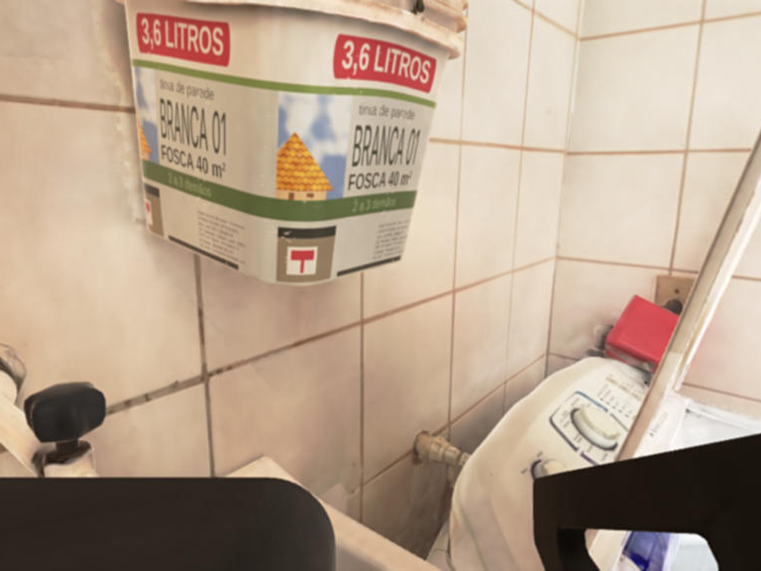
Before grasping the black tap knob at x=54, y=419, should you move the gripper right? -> no
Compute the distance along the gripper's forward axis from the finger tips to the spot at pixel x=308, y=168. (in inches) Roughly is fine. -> 6 in
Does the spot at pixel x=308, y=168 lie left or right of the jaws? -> left
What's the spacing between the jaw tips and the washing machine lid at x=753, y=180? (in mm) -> 326 mm
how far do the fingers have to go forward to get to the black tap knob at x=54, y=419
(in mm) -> 89 mm
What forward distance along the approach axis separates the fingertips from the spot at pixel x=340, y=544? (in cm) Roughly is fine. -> 33 cm
